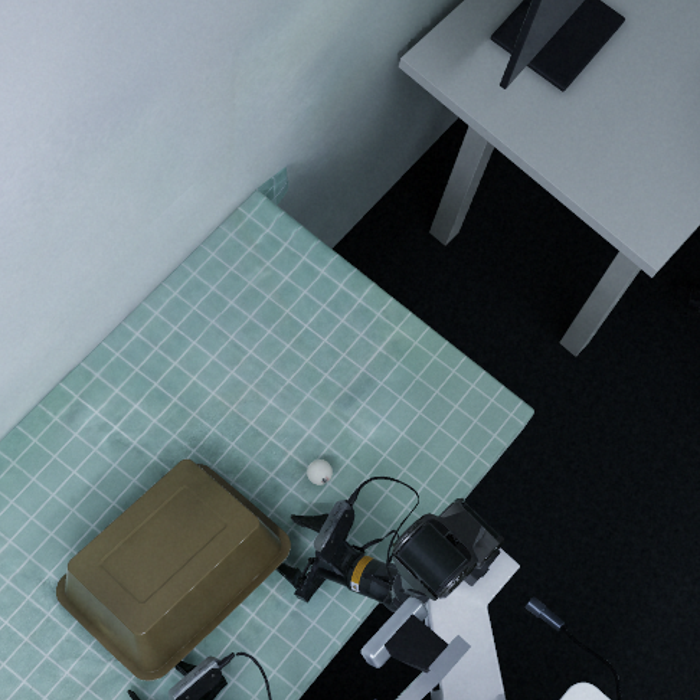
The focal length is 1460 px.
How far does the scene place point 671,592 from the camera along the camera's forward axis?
10.087 feet

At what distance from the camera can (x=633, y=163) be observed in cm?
260.8

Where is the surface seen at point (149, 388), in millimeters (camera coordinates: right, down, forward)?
(-321, 61, 2340)

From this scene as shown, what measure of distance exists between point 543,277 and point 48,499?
145.7 centimetres

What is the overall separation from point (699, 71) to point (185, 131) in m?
1.118

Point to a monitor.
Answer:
[553, 23]

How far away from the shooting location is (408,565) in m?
1.882

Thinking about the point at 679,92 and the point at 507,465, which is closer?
the point at 679,92

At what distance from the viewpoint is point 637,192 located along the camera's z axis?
8.485 ft

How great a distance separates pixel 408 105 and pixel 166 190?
37.91 inches

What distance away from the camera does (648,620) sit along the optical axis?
304.6 centimetres

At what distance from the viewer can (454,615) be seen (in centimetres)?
224.6

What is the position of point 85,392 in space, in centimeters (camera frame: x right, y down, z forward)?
(-41.9, 6.8, 232.4)

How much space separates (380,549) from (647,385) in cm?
117.2

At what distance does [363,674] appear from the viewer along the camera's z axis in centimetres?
293.3

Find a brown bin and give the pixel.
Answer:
(185, 589)

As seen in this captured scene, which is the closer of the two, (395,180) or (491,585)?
(491,585)

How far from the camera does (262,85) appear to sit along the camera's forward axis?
2182 mm

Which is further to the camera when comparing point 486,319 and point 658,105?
point 486,319
